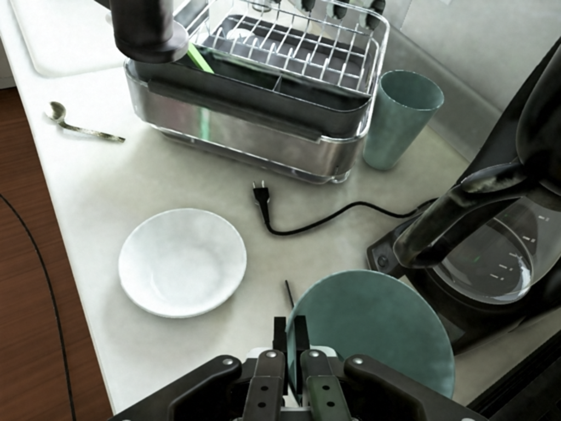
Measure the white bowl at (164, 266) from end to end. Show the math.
True size ≈ 13.5 cm
Endpoints: (118, 263), (246, 263)
Size in pixels = 246 − 118 = 128 px
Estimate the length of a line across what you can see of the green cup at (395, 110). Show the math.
True size ≈ 13.6 cm
Endpoints: (363, 152), (423, 76)
Size in pixels = √((423 − 363)² + (152 − 76)²) = 97 px
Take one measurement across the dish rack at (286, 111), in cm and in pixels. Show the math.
True size ≈ 35.0 cm
Endpoints: (129, 92), (376, 92)
Size in pixels = 376 − 129 = 247 px
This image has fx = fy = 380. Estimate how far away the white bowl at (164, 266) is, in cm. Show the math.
Distance = focal length × true size ÷ size in pixels = 380 × 13.5 ÷ 128 = 40.1 cm
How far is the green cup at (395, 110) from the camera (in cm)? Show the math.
Distance = focal length × true size ÷ size in pixels = 380 × 13.6 ÷ 97 = 53.3 cm
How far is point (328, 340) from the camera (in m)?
0.30
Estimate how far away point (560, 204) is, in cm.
33.9
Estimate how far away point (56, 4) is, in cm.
103.1
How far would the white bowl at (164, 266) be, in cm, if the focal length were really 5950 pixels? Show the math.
Distance = focal length × true size ÷ size in pixels = 5950 × 13.5 ÷ 128 = 627.5 cm
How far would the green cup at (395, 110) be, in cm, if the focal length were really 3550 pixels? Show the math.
Distance = focal length × true size ÷ size in pixels = 3550 × 13.6 ÷ 97 = 497.7 cm
